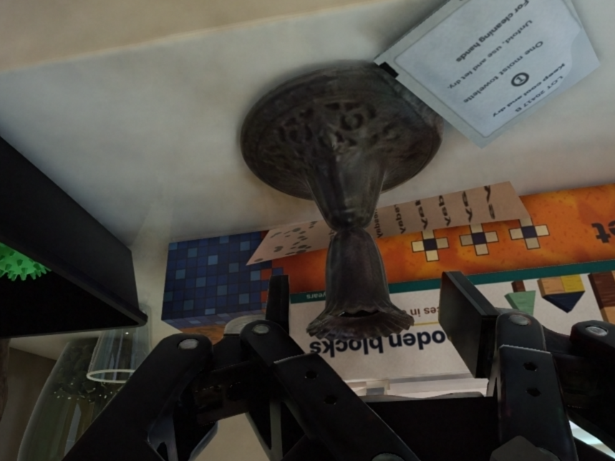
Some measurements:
Prompt: Question for the scene: gripper goes 0.013 m ahead in its facing direction — is the dark stand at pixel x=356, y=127 still beyond it? (yes/no)
Response: yes

Prompt: Relative move from jaws to the flat rectangular packet at pixel x=513, y=44, in m? Round it.
Response: 0.05 m to the right, 0.09 m up, 0.01 m forward

Prompt: Tell me how the hand must move, in its own frame, to be at the point at x=425, y=108. Answer in m. Round it.
Response: 0.03 m to the right, 0.07 m up, 0.03 m forward

Prompt: how much to move the arm left or right and up or down so it lines up with the point at x=86, y=105
Answer in m. Round it.
Response: 0.11 m to the left, 0.07 m up

